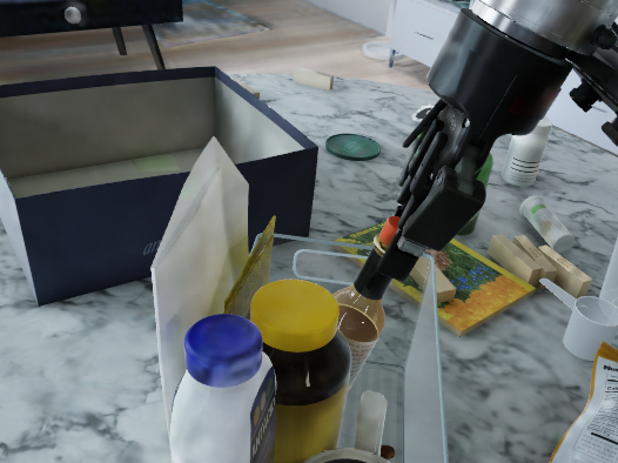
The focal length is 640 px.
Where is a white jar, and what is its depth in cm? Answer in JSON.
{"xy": [521, 156], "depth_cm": 90.3}
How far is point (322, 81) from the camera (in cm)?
115.5
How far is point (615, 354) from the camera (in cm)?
53.0
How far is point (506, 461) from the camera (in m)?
0.52
